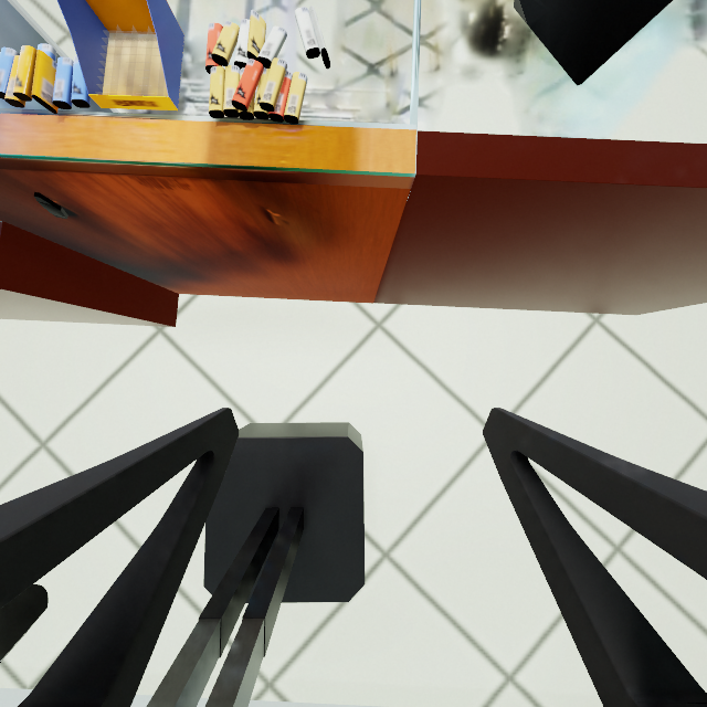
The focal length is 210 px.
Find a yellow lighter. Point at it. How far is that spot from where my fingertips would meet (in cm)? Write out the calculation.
Where the fingertips would meet: at (361, 422), depth ≈ 8.2 cm
Yellow lighter: at (23, 86), depth ≈ 33.8 cm
Forward = object depth - fingertip depth = 33.8 - 8.2 = 25.6 cm
Right of the fingertips ≈ -53.6 cm
Down from the fingertips ≈ -45.8 cm
Distance = sqrt(forward^2 + right^2 + down^2) = sqrt(25.6^2 + (-53.6)^2 + (-45.8)^2) = 75.0 cm
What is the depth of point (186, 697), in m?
0.357
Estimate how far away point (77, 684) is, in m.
0.042
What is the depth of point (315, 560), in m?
0.788
